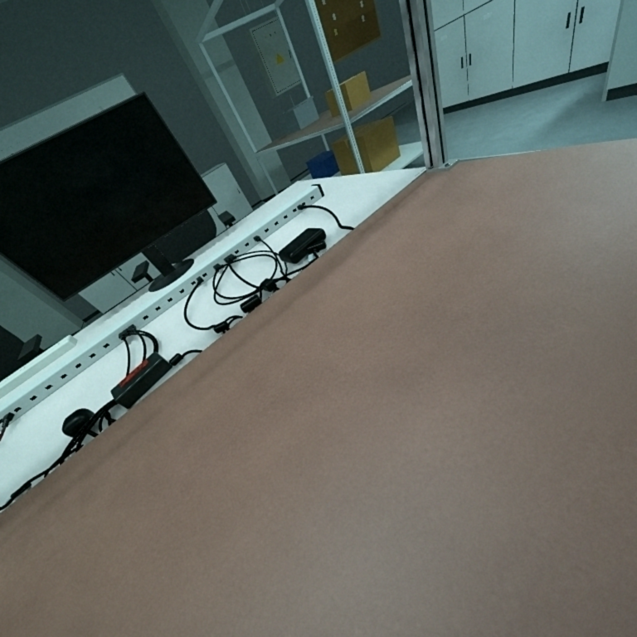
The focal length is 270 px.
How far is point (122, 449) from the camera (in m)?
0.425
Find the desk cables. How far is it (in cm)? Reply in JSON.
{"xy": [107, 406], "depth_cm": 51.1}
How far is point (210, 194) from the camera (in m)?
0.984
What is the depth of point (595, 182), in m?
0.412
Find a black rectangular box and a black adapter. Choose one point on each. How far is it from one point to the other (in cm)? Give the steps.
Black rectangular box: pixel (133, 386), depth: about 50.2 cm
Black adapter: pixel (310, 240), depth: about 64.8 cm
Offset across the image: about 45.2 cm
Depth offset = 64.8 - 50.2 = 14.6 cm
Straight-line distance = sqrt(offset across the image^2 + depth offset^2) = sqrt(45.2^2 + 14.6^2) = 47.5 cm
